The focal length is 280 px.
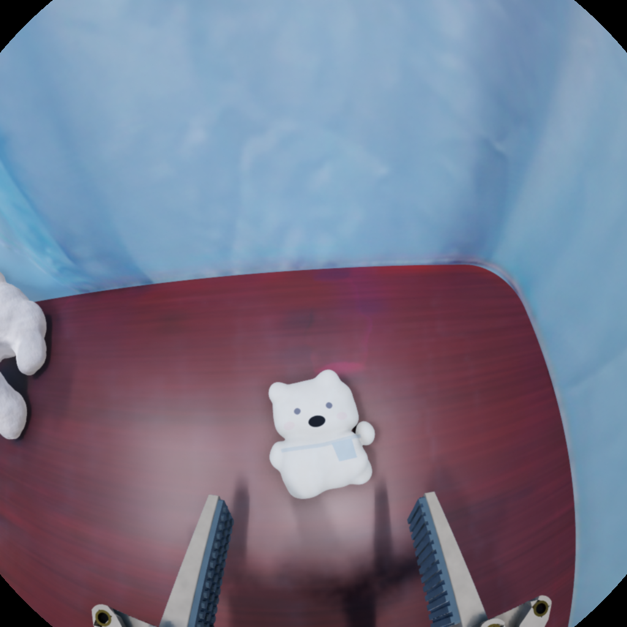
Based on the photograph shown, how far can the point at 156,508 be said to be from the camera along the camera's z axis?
0.13 metres

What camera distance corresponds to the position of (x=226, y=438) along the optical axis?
0.534 ft

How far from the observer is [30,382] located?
16.9 cm

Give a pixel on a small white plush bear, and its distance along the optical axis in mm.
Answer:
(312, 449), 138 mm

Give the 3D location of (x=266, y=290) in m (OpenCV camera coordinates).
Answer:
(-0.038, -0.018, 0.222)

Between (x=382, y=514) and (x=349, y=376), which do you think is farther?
(x=349, y=376)

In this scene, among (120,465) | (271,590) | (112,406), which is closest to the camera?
(271,590)

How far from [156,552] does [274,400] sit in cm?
14.0

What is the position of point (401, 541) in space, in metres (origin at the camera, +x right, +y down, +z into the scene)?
(0.055, 0.141, 0.127)

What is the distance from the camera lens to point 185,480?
0.15 metres

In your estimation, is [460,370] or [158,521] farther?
[460,370]

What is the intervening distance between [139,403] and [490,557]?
27.3cm

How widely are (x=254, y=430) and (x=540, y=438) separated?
0.710 feet

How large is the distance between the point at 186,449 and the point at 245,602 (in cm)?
11.2

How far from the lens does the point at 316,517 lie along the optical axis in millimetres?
138

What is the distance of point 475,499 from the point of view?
0.449 feet

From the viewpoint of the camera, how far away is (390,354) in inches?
7.63

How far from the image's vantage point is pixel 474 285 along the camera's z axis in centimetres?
22.7
